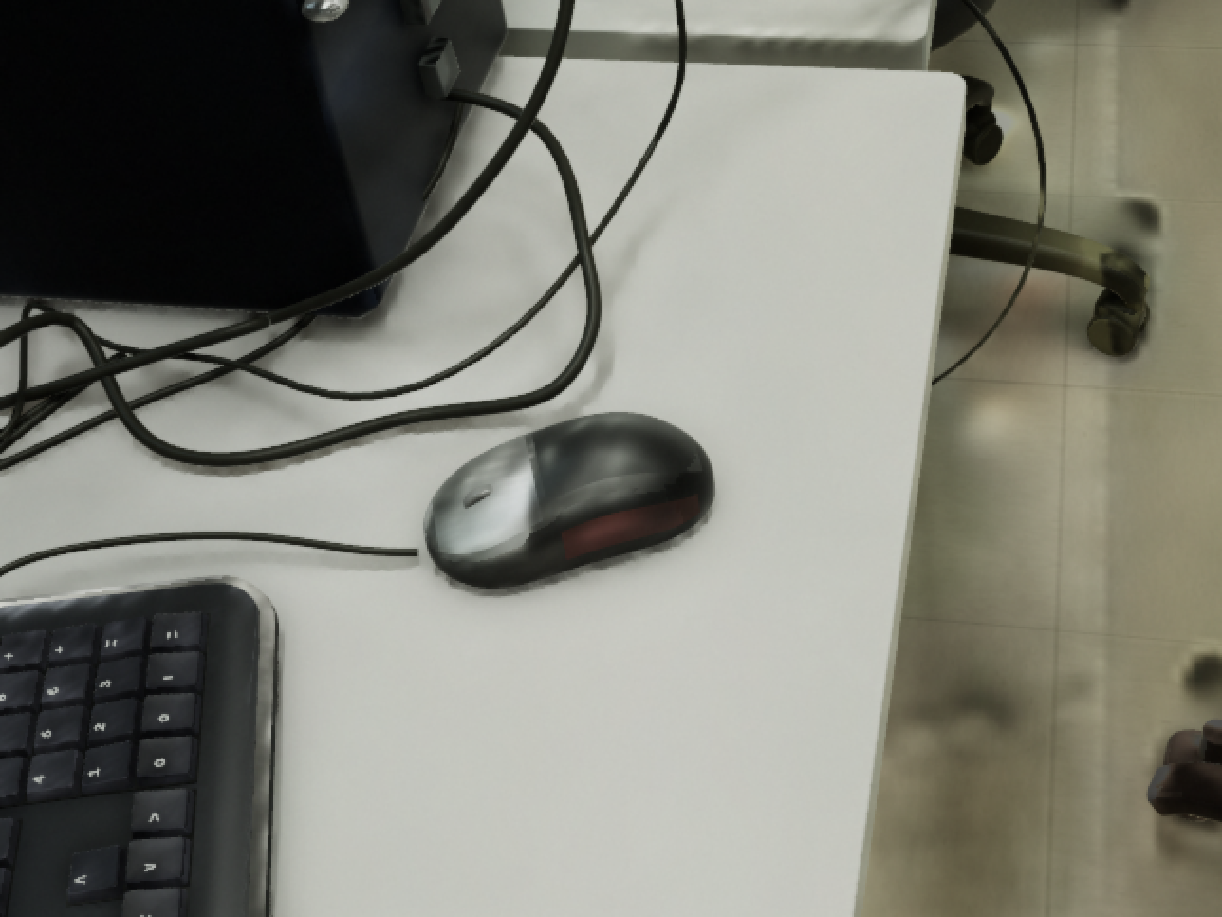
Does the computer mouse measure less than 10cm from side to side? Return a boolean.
true
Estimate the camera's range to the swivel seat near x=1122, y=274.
167.0cm
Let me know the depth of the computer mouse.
66.5cm
